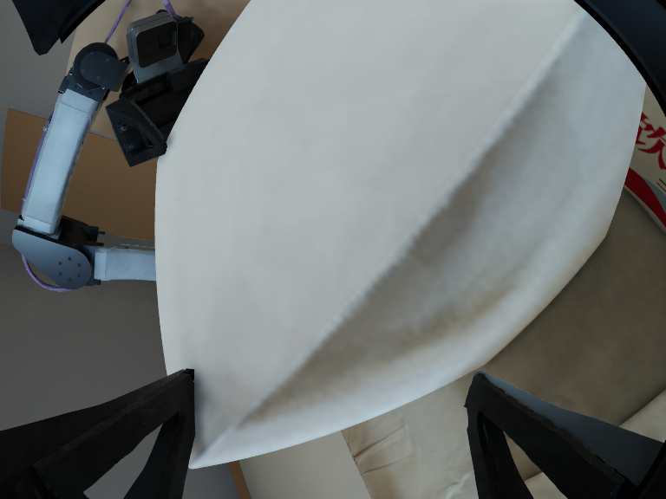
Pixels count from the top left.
[request] how about the spot at 460,342, is it farther than 0.076 m from the camera
[reply] Yes
[request] please estimate depth for the spot at 318,423
[m] No need to be exact.
[reply] 0.11 m
[request] How far does the spot at 655,106 lie from the point of view of this shot (m)? No need to be exact.
[reply] 0.12 m
[request] Given the spot at 579,448 and the spot at 315,52, return the one closer to the camera.
[reply] The spot at 579,448
[request] For this image, determine the depth of the spot at 487,439. [m] No need to be exact.
[reply] 0.07 m
[request] what's the real distance the spot at 318,423 to the spot at 460,342
[m] No need to be exact.
[reply] 0.07 m
[request] What's the distance from my viewpoint to the spot at 389,361 (m)? No need to be exact.
[reply] 0.09 m
